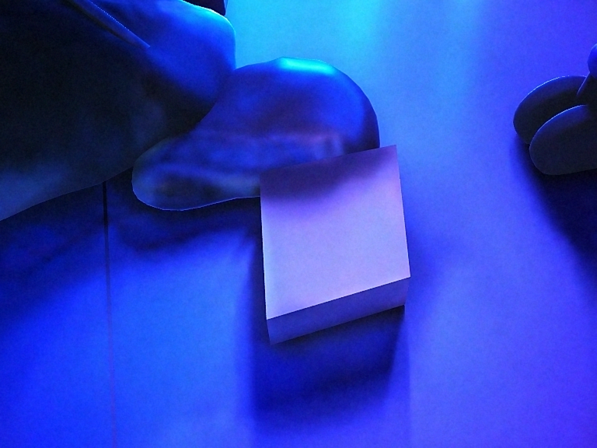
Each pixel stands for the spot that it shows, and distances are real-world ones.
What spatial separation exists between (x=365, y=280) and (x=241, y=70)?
203 mm

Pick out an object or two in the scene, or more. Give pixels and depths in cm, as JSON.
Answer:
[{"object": "box", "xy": [323, 264], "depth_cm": 38.7}]

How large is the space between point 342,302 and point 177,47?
0.703 feet

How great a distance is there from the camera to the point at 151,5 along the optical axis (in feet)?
1.566

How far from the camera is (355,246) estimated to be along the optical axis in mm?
394

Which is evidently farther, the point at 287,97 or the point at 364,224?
the point at 287,97

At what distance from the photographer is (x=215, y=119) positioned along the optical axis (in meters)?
0.459

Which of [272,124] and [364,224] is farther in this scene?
[272,124]

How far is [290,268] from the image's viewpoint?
38.6 centimetres

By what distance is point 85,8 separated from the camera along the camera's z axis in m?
0.429

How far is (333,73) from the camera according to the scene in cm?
49.5

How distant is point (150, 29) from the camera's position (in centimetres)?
45.7

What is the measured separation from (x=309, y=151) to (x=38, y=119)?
17.0cm

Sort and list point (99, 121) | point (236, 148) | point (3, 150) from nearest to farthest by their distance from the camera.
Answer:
point (3, 150) < point (99, 121) < point (236, 148)

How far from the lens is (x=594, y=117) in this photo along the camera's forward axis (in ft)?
1.391

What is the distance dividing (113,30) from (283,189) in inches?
5.90

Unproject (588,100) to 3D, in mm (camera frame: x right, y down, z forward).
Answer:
(184, -78, 430)

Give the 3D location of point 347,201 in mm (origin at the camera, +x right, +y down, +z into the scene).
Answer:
(30, -14, 413)
